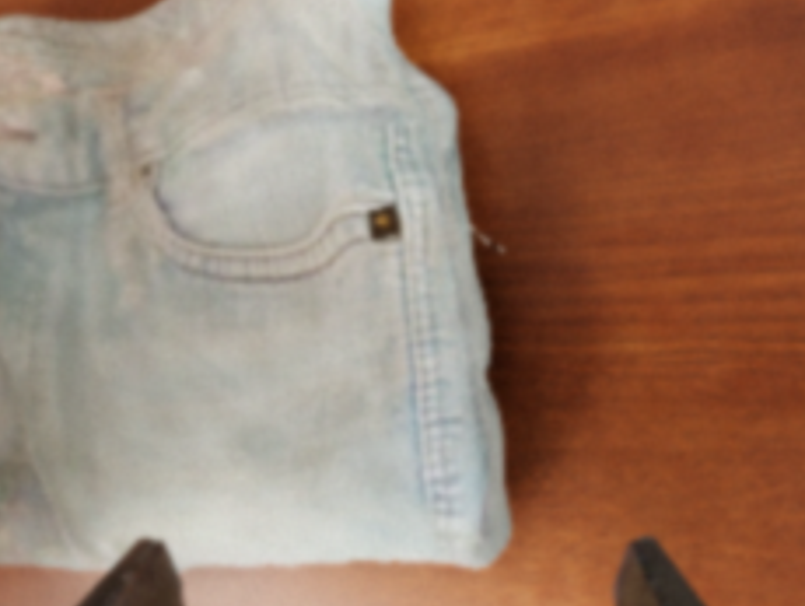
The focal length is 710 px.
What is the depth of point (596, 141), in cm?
21.9
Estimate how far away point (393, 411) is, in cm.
20.1
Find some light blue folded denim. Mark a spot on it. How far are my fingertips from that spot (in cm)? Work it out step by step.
Where the fingertips would meet: pixel (398, 560), depth ≈ 11.2 cm
Light blue folded denim: pixel (152, 306), depth ≈ 24.6 cm
Ahead = object depth − fingertip depth = 24.6 − 11.2 = 13.4 cm
Right of the fingertips ≈ -9.1 cm
Down from the fingertips ≈ -5.9 cm
Total distance = √(ahead² + right² + down²) = √(13.4² + (-9.1)² + (-5.9)²) = 17.2 cm
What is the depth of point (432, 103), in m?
0.217
